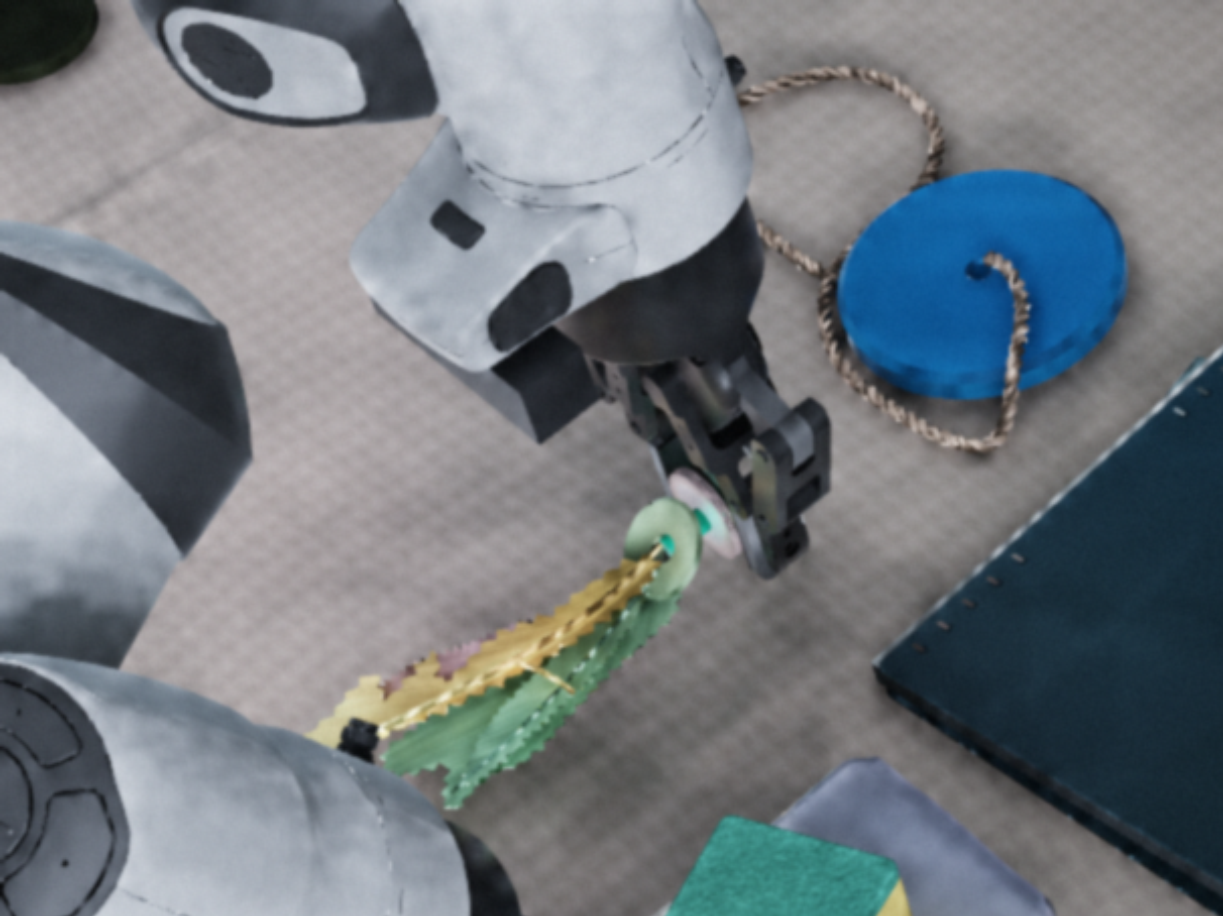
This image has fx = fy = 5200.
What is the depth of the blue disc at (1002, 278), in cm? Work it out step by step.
Physical size ≈ 10.4 cm
Endpoints: (841, 316), (1123, 251)
Apparent size = sqrt((1123 - 841)^2 + (316 - 251)^2) = 289 px
Depth = focal length * physical size / apparent size = 5200 * 10.4 / 289 = 187.1 cm
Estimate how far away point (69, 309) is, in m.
1.271
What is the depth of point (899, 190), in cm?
192.8
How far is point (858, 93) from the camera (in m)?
1.966
